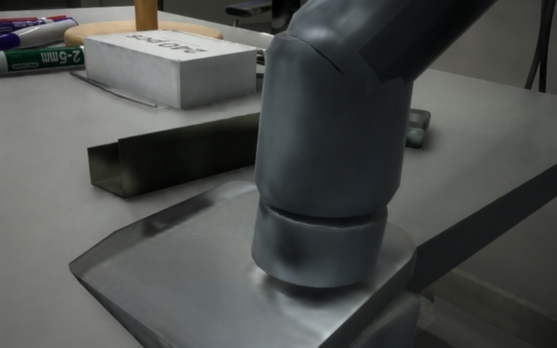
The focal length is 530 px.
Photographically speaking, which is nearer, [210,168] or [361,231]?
[361,231]

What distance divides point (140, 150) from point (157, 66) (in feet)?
0.493

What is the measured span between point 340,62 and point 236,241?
86mm

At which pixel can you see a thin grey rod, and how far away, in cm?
(149, 103), 35.8 cm

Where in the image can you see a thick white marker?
(35,32)

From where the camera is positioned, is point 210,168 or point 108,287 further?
point 210,168

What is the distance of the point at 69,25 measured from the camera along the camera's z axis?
579 mm

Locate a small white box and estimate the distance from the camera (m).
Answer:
(187,65), 0.351 m

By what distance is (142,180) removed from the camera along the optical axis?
0.765ft

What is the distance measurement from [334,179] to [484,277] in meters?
1.152

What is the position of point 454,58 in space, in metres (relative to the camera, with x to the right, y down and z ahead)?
(0.364, -0.240, 1.099)

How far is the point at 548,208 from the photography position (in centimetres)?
103.3

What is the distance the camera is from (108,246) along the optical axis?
7.67 inches

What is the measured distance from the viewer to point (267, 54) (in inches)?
5.46

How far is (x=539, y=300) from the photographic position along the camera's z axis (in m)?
1.093

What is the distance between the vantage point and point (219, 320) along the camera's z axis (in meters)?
0.143

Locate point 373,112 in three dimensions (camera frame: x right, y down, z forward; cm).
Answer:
(2.3, -1.5, 12.9)

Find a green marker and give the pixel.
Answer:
[61,59]

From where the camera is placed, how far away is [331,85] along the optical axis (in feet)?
0.415

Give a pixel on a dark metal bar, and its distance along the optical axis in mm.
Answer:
(183, 147), 241 mm

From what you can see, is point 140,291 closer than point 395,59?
No
